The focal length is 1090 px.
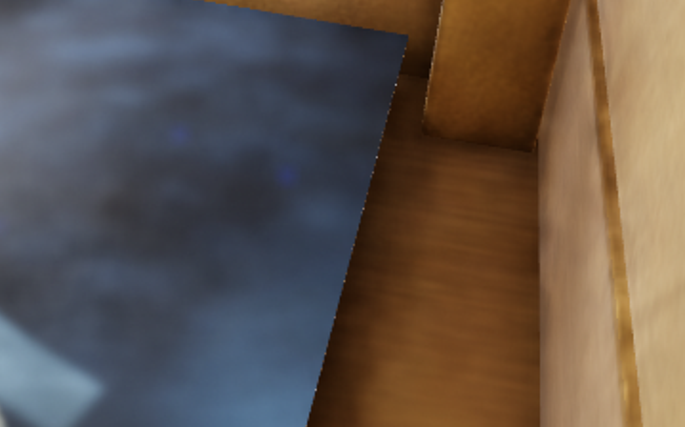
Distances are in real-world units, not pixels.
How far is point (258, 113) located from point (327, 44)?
0.084 ft

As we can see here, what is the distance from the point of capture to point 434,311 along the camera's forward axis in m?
0.155

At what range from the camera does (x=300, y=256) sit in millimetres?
151

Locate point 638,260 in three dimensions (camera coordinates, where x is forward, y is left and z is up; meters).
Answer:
(0.102, -0.027, -0.004)

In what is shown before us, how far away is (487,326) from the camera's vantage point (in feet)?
0.503

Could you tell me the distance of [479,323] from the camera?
154mm

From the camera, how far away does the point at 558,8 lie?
0.176 m

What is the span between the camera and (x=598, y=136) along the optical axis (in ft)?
0.439

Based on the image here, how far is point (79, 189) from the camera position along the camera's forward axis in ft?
0.518

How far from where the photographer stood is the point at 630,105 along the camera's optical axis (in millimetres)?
118

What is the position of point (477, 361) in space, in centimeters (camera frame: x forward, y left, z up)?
(14.7, -1.8, -2.0)

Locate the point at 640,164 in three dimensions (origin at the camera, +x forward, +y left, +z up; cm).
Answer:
(10.8, -2.9, 0.5)

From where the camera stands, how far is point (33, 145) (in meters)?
0.165

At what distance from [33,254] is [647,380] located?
0.088 m
